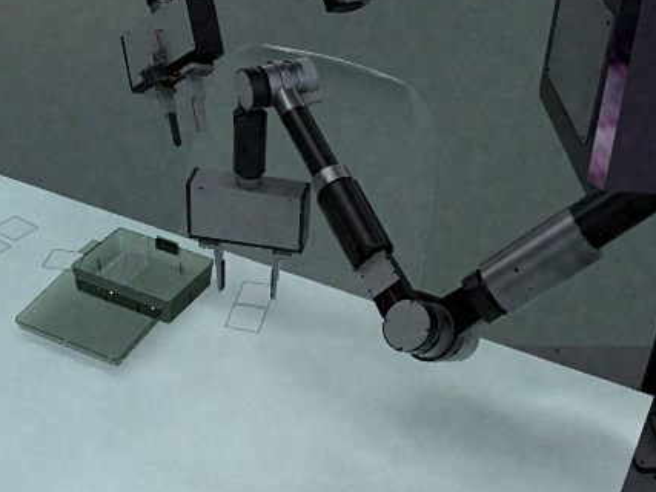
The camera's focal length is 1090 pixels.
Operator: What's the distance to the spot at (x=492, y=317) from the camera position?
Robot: Its depth is about 4 feet.
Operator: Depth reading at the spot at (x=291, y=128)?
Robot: 4 feet from the camera.
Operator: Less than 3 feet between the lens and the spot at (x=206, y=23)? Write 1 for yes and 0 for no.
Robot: 0
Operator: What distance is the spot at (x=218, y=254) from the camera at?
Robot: That's 5 feet.
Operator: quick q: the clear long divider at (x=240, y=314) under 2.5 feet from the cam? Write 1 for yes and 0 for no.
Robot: 0
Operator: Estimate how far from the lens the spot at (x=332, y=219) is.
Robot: I'd say 4 feet.
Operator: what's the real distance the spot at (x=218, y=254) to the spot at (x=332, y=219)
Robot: Roughly 1 foot in a straight line.
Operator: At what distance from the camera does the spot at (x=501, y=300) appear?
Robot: I'd estimate 4 feet.
